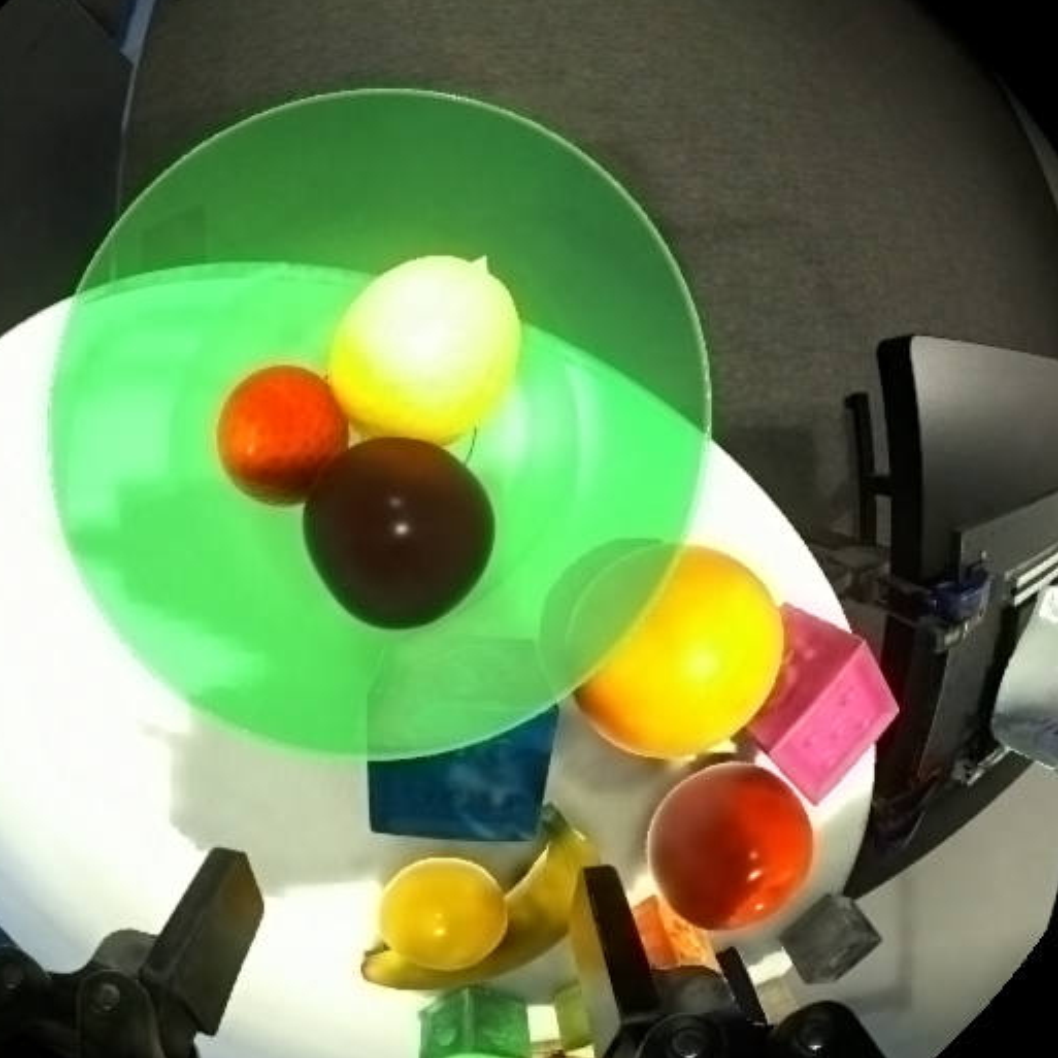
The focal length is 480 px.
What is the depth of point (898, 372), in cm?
24.2
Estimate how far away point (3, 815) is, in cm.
20.6
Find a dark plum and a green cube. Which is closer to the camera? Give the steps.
Dark plum: pixel (427, 522), depth: about 11.2 cm
Green cube: pixel (465, 1021), depth: about 19.6 cm
Compare the depths: 11.2 < 19.6
Answer: dark plum
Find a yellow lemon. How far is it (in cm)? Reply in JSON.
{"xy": [458, 345], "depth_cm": 11.2}
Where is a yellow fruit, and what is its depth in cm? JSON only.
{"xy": [434, 904], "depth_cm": 15.5}
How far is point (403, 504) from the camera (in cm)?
11.1
